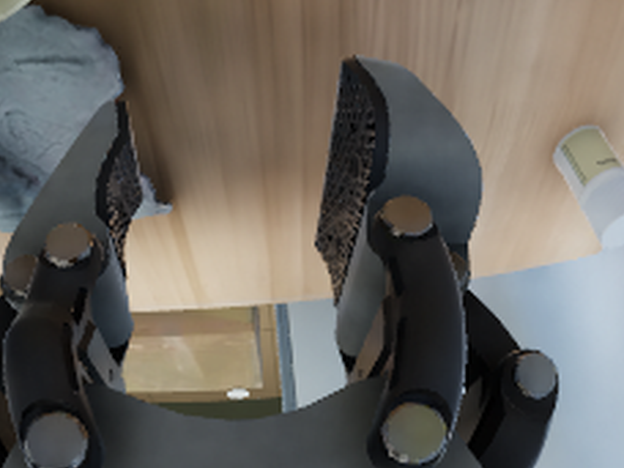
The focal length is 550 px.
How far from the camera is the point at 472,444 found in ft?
0.259

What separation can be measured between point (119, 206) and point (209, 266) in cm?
26.5

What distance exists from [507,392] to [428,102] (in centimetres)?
5.0

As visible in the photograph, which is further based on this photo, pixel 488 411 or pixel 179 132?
pixel 179 132

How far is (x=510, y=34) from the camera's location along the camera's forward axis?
0.251 metres

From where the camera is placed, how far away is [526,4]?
0.779ft

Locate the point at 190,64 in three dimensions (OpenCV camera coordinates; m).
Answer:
(-0.057, -0.079, 0.241)

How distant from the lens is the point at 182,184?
0.304 metres

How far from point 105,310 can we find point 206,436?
3.6 centimetres

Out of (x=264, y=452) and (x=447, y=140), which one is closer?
(x=264, y=452)

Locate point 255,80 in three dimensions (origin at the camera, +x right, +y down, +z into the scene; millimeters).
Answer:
(-27, -73, 254)

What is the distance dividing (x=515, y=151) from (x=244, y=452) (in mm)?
297

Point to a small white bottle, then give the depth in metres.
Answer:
(570, 157), 0.308 metres

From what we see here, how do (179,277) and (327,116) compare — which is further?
(179,277)

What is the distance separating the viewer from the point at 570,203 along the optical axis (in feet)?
1.225

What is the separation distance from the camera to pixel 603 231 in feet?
0.922

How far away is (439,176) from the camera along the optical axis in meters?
0.088

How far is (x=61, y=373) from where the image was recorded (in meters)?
0.062
